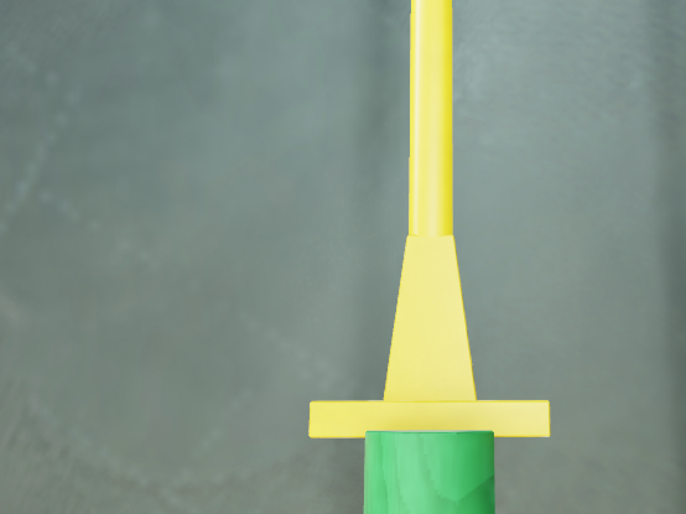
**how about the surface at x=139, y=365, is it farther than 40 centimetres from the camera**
No.

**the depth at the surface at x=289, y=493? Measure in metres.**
0.243 metres.

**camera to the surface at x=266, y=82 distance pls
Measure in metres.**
0.258 metres.

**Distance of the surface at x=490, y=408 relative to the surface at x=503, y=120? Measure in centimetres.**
10.8 centimetres.

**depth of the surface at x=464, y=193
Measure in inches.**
9.2 inches.

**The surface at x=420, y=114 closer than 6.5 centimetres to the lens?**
No.

